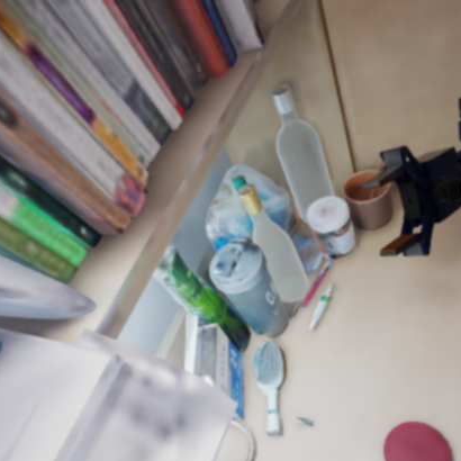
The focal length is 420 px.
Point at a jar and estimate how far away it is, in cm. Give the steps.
Pixel: (336, 244)
Endpoints: (316, 245), (355, 234)
Span in the image = sqrt((355 - 316)^2 + (245 - 234)^2) = 41 px
Physical span: about 8.2 cm
Distance = focal length * physical span / span in the image = 420 * 8.2 / 41 = 84.0 cm
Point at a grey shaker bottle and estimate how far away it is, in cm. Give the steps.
Pixel: (258, 315)
Endpoints: (245, 318), (279, 298)
Span in the image = sqrt((279 - 245)^2 + (318 - 298)^2) = 39 px
Physical span: about 7.3 cm
Distance = focal length * physical span / span in the image = 420 * 7.3 / 39 = 78.6 cm
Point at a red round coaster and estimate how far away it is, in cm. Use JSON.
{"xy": [406, 454], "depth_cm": 60.7}
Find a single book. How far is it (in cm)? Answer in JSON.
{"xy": [51, 86], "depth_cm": 29.7}
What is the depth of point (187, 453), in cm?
25.4
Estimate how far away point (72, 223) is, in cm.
34.4
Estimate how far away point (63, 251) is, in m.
0.344
